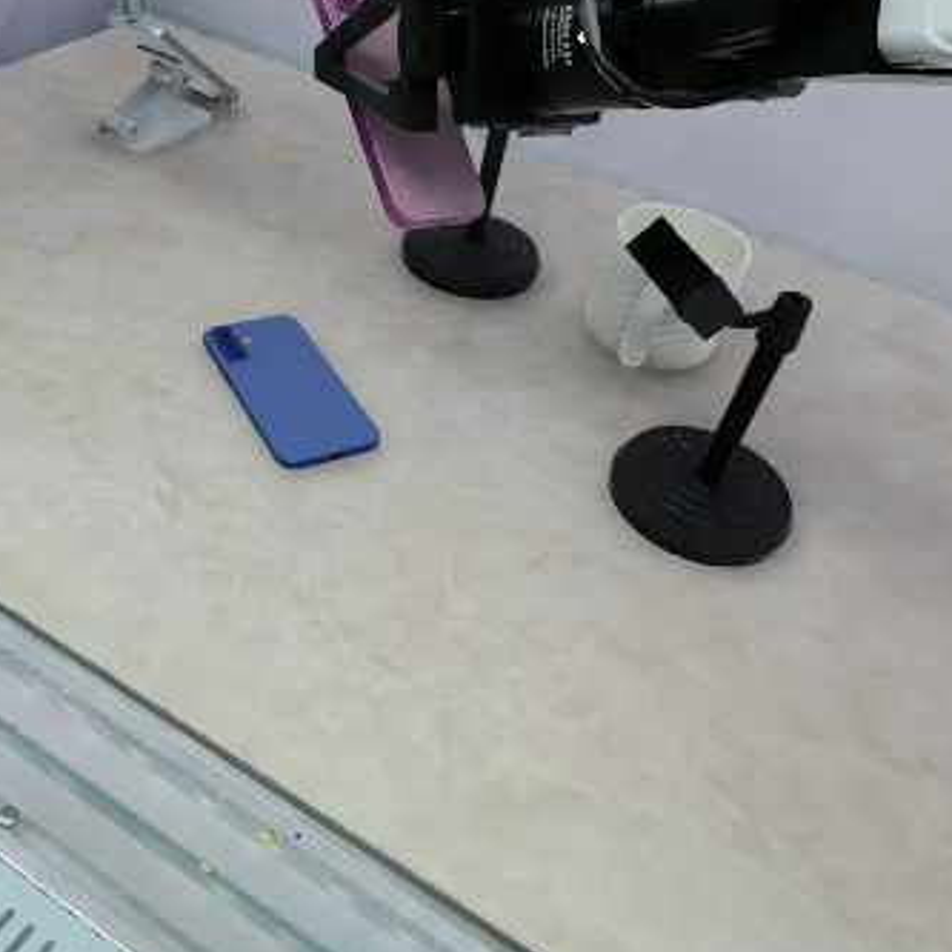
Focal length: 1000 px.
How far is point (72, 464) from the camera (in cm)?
59.3
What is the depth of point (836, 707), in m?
0.525
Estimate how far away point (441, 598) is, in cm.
54.9
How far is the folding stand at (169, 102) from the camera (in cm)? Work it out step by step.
Actual size ≈ 9.2 cm
Edges: (145, 154), (188, 63)
Apparent size = √((188 − 145)² + (154 − 63)²) = 101 px
Distance from the camera = focal length × actual size ÷ apparent size = 1000 × 9.2 ÷ 101 = 91.1 cm
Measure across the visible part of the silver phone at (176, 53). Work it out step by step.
Actual size ≈ 15.0 cm
Edges: (107, 8), (239, 95)
Apparent size = √((239 − 107)² + (95 − 8)²) = 158 px
